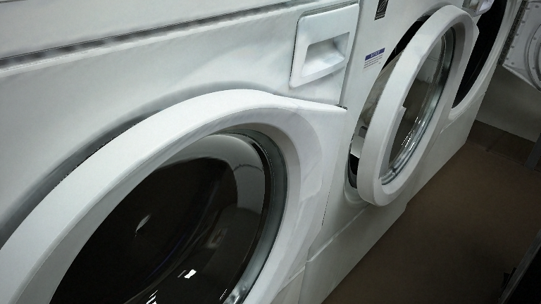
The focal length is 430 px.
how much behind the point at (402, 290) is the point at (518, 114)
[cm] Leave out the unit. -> 65.6
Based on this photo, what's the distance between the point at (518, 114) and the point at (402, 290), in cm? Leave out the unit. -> 114.8
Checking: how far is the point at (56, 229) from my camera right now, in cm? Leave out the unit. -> 33.1
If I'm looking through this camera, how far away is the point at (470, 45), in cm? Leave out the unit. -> 108.6
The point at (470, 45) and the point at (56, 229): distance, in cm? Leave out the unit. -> 106.4
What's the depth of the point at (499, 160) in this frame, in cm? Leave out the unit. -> 203.9
